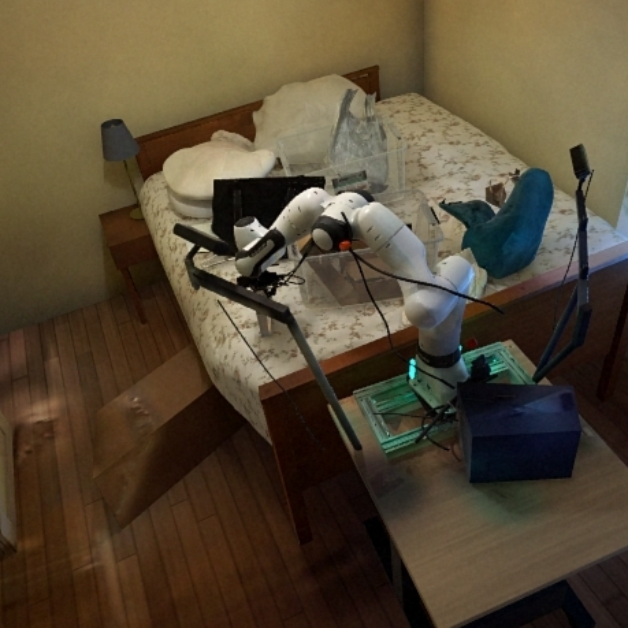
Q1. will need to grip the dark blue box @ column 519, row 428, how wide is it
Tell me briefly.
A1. The dark blue box @ column 519, row 428: about 33 cm.

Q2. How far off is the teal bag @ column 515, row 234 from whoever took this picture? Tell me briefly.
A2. It's about 218 cm away.

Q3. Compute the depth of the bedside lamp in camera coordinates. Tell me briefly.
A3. About 297 cm.

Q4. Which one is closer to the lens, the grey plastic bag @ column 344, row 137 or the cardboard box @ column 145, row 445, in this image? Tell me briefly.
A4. It's the cardboard box.

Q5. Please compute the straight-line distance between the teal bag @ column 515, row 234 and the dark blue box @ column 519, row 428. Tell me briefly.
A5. It's about 88 cm.

